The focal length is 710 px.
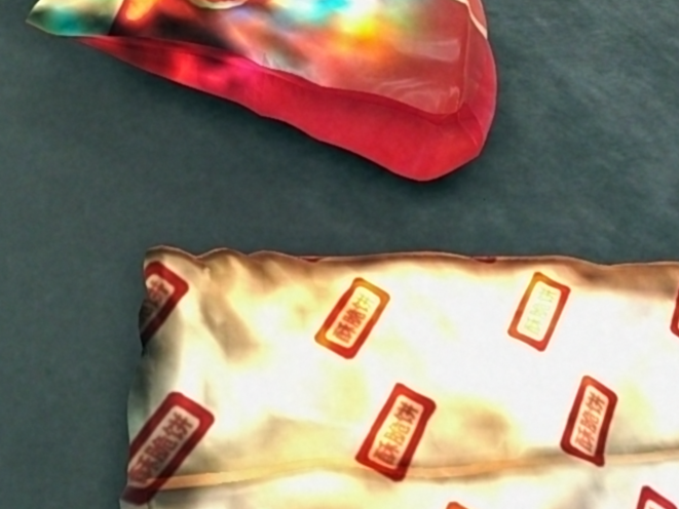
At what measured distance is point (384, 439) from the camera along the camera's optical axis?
4.84 inches

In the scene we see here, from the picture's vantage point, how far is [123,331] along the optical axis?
0.157 meters

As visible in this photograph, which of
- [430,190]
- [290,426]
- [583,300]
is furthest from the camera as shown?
[430,190]

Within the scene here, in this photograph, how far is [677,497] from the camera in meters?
0.127

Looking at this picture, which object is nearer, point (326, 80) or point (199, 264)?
point (199, 264)

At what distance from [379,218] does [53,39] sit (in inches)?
3.94

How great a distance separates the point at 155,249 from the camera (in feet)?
0.439

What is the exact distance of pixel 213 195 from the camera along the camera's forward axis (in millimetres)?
183

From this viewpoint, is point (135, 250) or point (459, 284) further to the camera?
point (135, 250)

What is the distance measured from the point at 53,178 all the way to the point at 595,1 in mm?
220

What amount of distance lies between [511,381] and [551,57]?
6.21 inches

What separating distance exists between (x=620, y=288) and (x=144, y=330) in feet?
0.319

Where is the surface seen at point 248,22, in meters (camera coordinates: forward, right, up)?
(0.170, -0.021, 0.055)

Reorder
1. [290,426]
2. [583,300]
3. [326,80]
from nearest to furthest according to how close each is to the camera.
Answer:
1. [290,426]
2. [583,300]
3. [326,80]

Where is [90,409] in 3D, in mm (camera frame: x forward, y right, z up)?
(146, -49, -31)

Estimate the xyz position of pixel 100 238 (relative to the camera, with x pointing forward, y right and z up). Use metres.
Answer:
(0.169, -0.054, 0.004)

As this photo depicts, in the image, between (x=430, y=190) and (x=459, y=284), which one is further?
(x=430, y=190)

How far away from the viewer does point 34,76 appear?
7.54 inches

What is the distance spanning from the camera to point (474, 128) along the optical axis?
18.9 cm

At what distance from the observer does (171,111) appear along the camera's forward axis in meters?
0.195

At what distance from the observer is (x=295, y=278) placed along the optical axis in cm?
13.9

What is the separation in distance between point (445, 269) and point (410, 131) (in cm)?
5.1

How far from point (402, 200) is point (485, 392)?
0.251 feet
